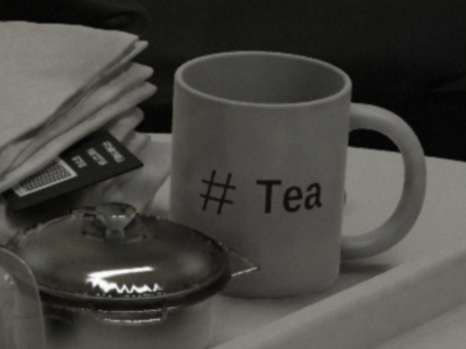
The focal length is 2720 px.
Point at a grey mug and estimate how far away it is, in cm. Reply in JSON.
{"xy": [262, 198], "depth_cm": 123.0}
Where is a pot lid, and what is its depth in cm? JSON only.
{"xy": [119, 249], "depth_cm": 115.9}
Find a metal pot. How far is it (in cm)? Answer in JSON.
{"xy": [182, 293], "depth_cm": 114.6}
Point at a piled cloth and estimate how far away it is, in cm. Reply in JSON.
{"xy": [114, 99], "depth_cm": 130.6}
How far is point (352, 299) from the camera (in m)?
1.169
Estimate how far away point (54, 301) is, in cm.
114.5
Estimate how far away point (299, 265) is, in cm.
124.9
